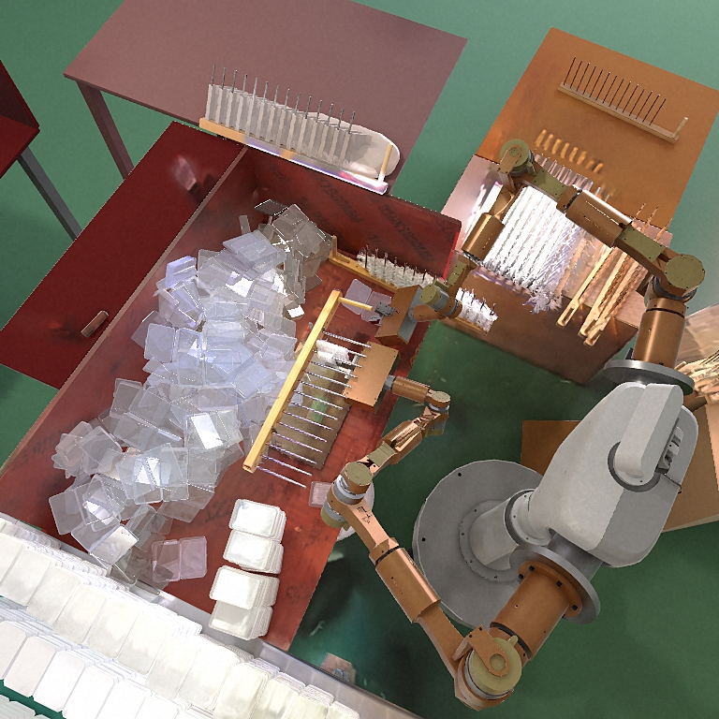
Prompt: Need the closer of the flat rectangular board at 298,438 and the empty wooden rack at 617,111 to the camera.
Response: the flat rectangular board

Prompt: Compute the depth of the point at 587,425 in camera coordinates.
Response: about 1.16 m

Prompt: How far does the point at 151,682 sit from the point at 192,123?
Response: about 1.28 m

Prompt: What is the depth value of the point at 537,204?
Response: about 2.11 m

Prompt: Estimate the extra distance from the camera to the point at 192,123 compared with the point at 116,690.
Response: about 0.51 m

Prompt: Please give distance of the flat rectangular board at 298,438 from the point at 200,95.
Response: about 0.92 m

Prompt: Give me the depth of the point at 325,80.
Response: about 1.66 m

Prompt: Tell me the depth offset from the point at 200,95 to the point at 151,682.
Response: about -0.57 m

